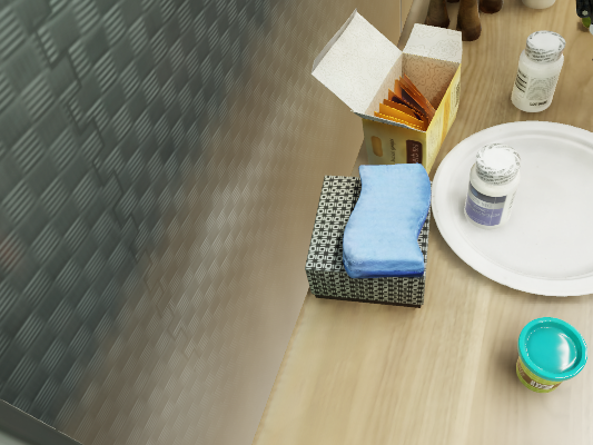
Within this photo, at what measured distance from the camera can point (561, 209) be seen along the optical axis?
55.6 centimetres

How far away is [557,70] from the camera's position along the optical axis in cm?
59.4

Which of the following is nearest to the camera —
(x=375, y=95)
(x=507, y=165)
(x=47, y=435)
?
(x=47, y=435)

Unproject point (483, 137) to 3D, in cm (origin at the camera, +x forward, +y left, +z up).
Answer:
(60.1, -20.5, 9.3)

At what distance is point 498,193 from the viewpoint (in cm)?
50.6

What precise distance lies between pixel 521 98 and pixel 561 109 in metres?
0.051

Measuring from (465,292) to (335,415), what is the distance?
169 mm

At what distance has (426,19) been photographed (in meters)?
0.744

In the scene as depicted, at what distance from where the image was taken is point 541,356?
42.6cm

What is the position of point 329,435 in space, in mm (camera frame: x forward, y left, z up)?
(466, -28, -180)

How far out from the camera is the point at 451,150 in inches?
23.57

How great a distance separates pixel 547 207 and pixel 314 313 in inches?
10.37

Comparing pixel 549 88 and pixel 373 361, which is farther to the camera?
pixel 549 88

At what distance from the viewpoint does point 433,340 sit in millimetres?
499

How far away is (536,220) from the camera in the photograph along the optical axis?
1.815ft

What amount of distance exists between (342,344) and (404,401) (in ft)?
0.247

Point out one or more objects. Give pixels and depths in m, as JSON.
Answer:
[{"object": "blue sponge", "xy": [402, 203], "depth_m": 0.494}, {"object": "white plate", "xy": [571, 203], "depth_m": 0.559}, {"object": "white pill bottle", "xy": [539, 90], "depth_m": 0.612}]

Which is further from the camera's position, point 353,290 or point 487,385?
point 353,290
